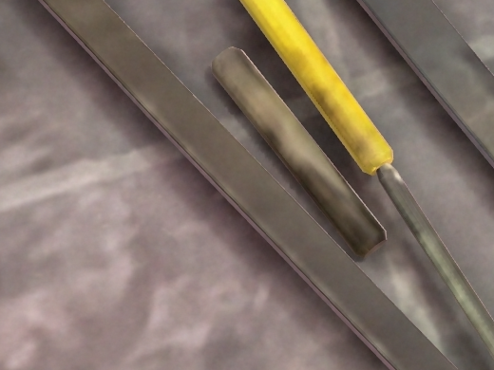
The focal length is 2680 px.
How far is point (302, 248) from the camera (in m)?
0.781
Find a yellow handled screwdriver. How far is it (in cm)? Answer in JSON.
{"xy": [353, 138], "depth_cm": 78.8}
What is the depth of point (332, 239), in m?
0.783
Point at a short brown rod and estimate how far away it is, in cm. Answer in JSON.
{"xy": [370, 232], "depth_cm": 79.1}
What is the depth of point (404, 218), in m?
0.785
